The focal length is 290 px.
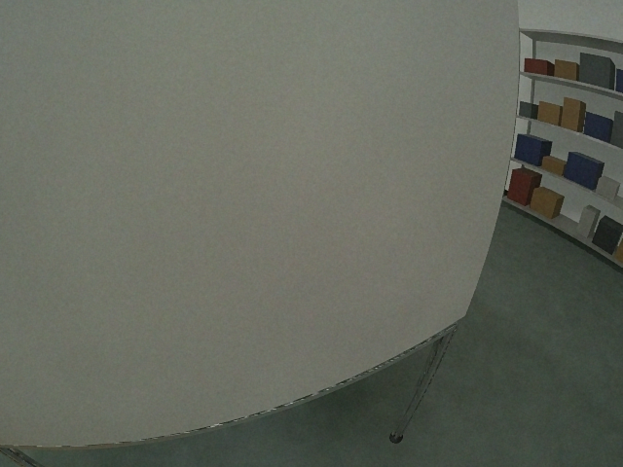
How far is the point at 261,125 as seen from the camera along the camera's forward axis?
0.617ft

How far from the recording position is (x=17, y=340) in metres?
0.157

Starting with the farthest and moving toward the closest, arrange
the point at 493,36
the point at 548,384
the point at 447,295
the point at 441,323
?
1. the point at 548,384
2. the point at 441,323
3. the point at 447,295
4. the point at 493,36

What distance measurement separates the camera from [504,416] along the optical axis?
819 millimetres

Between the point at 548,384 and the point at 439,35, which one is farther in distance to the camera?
the point at 548,384

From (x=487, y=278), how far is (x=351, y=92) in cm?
185.9

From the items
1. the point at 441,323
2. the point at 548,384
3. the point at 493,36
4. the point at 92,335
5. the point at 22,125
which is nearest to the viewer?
the point at 22,125

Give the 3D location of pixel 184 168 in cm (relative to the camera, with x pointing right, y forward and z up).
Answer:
(-8.7, 17.9, 4.4)

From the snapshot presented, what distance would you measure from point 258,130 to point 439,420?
1.198 meters

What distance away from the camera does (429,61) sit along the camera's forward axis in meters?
0.216

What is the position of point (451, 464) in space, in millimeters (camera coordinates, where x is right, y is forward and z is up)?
(507, 706, -839)

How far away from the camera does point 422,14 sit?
19.1cm

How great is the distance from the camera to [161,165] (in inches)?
6.71

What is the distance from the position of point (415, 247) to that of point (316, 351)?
0.171 metres

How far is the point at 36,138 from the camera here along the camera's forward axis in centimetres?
11.9

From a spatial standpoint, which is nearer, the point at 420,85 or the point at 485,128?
the point at 420,85

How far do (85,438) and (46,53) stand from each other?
0.464 metres

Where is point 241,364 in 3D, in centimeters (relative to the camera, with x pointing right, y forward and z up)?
(-7.7, 28.5, -14.4)

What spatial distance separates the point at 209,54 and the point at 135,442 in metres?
0.502

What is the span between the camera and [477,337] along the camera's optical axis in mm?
1228

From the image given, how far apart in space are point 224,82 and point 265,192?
0.087 meters

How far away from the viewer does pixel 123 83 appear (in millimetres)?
135
